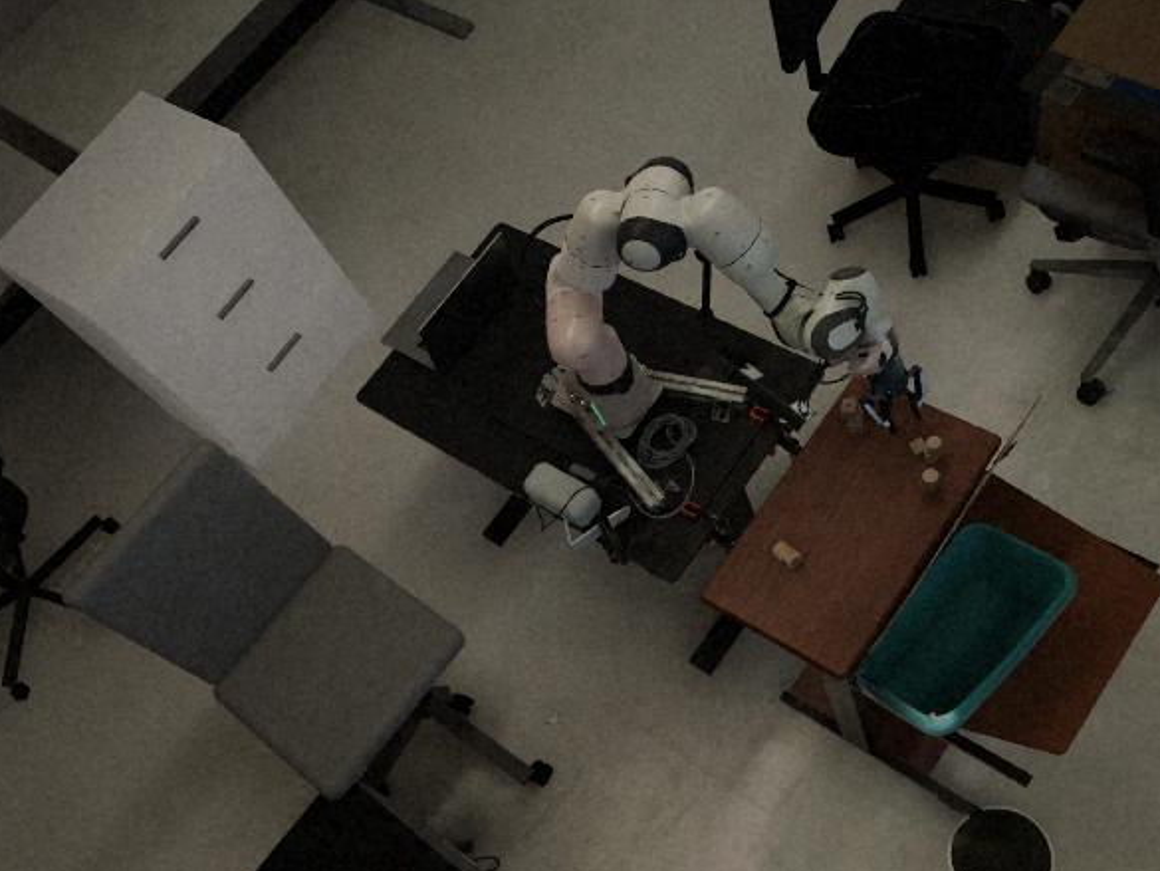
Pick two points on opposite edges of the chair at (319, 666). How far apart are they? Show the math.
Actual span ≈ 49.4 cm
Edge pixels: (262, 741), (388, 577)
Span in pixels = √((388 − 262)² + (741 − 577)²) = 207 px
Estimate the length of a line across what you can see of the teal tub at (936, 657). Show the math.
Actual span ≈ 41.2 cm
Edge pixels: (896, 713), (1030, 545)
Span in pixels = √((1030 − 896)² + (713 − 545)²) = 215 px
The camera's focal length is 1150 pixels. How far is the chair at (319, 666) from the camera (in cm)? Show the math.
Depth = focal length × actual span ÷ span in pixels = 1150 × 49.4 ÷ 207 = 274.4 cm
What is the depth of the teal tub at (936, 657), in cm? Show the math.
Depth = focal length × actual span ÷ span in pixels = 1150 × 41.2 ÷ 215 = 220.4 cm
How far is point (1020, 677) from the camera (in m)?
2.240
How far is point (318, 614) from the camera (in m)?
2.873
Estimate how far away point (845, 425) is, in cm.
240.9
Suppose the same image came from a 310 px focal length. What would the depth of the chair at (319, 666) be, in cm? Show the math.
Depth = focal length × actual span ÷ span in pixels = 310 × 49.4 ÷ 207 = 74.0 cm
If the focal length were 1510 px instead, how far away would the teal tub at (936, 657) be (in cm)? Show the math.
Depth = focal length × actual span ÷ span in pixels = 1510 × 41.2 ÷ 215 = 289.4 cm
